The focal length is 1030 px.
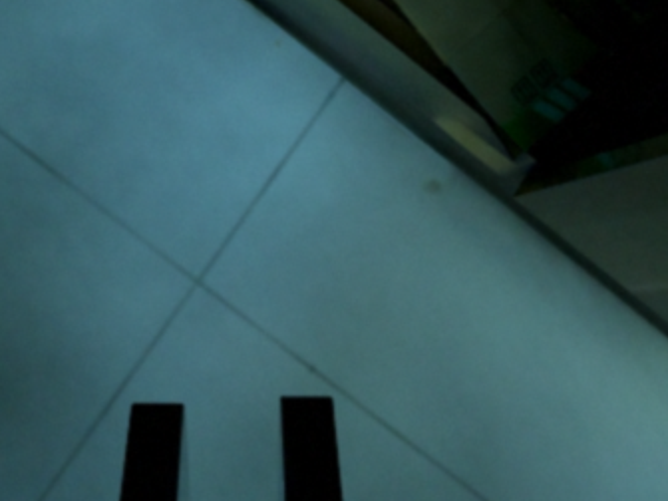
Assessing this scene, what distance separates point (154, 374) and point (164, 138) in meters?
0.157

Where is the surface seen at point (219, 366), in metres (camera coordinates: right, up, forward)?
(-0.076, -0.077, 0.683)

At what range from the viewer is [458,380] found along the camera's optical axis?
0.744m

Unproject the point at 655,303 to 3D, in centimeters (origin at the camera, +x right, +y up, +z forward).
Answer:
(21.5, -3.5, 72.5)

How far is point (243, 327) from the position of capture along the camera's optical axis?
2.267 ft

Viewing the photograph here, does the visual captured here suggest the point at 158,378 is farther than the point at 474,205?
No

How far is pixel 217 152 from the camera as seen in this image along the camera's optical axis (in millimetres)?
695

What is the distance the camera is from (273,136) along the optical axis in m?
0.711

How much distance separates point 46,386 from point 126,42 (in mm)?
232

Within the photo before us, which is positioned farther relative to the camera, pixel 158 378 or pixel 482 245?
pixel 482 245

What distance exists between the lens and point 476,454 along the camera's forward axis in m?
0.743

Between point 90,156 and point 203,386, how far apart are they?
169mm

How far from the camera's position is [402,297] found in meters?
0.734

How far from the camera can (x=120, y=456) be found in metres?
0.654

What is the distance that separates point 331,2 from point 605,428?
1.219 ft

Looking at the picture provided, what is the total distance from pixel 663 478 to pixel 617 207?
258 millimetres

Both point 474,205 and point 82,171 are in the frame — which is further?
point 474,205

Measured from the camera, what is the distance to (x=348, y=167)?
729 millimetres

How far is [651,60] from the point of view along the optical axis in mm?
722

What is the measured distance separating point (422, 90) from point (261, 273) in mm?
162

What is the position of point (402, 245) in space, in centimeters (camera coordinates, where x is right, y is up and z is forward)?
(4.8, 0.4, 73.8)
